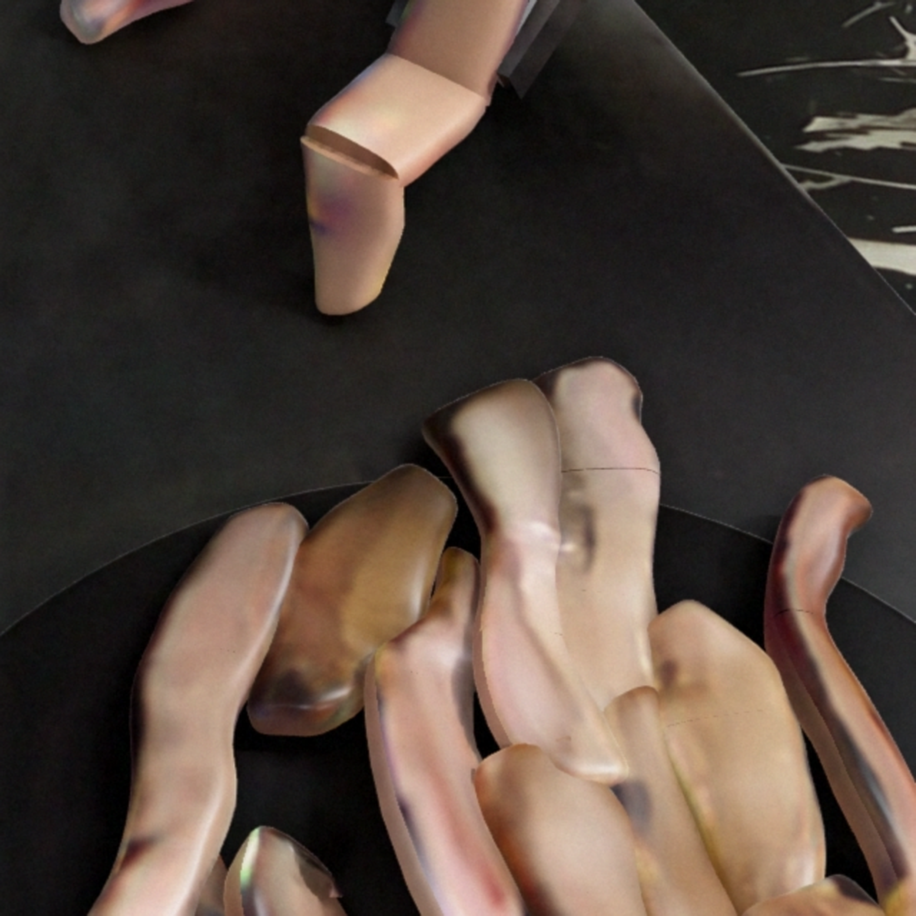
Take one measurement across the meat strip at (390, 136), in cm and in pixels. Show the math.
True size: about 3.5 cm
Opposite edges: (329, 100), (434, 162)
Size in the image = sqrt((434 - 329)^2 + (162 - 100)^2) = 122 px
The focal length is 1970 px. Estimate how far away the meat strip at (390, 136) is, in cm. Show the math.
Depth = focal length * true size / size in the image = 1970 * 3.5 / 122 = 56.5 cm
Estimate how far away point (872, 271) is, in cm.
60.4
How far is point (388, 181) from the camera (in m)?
0.54
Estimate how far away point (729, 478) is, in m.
0.54
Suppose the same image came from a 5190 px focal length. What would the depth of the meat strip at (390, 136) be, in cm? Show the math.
Depth = focal length * true size / size in the image = 5190 * 3.5 / 122 = 148.9 cm
